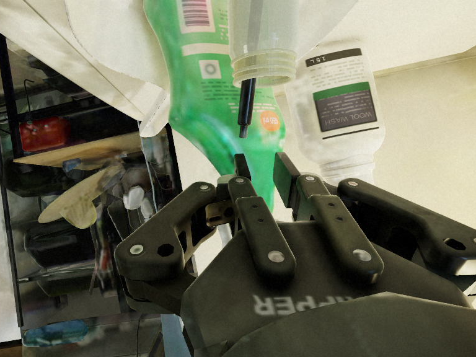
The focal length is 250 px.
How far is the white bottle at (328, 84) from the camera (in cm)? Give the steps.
Real size ≈ 16.4 cm
Edge pixels: (320, 45), (345, 157)
Apparent size = √((345 - 320)² + (157 - 45)²) = 115 px
Depth = focal length × real size / apparent size = 250 × 16.4 / 115 = 35.7 cm
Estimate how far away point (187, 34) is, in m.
0.195
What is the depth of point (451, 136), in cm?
59.9
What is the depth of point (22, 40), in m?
0.234
